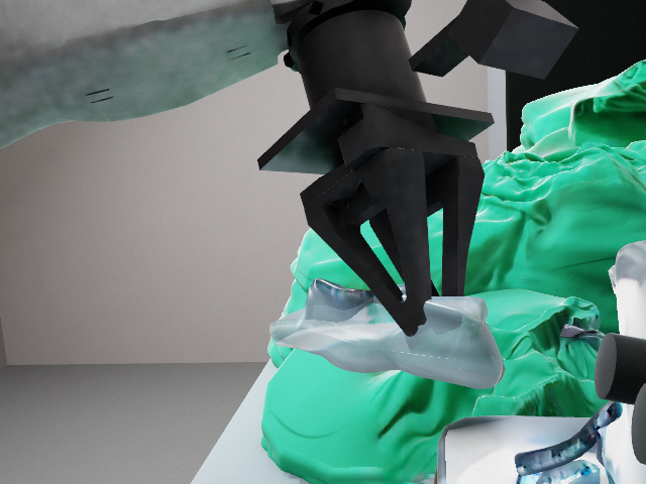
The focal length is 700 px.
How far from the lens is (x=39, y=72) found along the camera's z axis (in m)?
0.334

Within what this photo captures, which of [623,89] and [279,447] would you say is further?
[623,89]

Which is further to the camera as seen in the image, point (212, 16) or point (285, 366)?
point (285, 366)

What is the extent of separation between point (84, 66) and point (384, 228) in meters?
0.166

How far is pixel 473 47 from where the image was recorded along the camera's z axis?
27.3cm

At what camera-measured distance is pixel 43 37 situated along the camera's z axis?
324 millimetres

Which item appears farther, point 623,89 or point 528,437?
point 623,89

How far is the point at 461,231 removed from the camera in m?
0.324

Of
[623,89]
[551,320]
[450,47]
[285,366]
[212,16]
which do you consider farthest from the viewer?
[623,89]

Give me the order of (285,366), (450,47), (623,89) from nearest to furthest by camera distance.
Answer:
(450,47) → (285,366) → (623,89)

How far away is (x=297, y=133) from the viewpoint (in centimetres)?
31.6

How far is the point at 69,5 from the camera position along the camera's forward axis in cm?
32.5

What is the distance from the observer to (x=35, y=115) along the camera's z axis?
1.175 feet

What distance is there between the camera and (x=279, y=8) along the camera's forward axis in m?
0.354

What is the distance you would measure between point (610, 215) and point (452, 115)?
0.314m

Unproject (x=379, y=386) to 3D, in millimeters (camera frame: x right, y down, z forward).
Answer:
(41, 107, 520)

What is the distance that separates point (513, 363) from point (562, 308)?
0.068 metres

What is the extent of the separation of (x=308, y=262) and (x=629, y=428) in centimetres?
52.0

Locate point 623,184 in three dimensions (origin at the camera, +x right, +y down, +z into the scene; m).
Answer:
(0.254, -0.049, 0.597)

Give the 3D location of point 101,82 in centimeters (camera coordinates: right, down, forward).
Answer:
(-11.0, -8.0, 35.0)

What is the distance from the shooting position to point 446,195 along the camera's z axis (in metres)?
0.330

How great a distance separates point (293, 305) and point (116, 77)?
41.6cm

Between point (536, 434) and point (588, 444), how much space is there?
5.8 centimetres
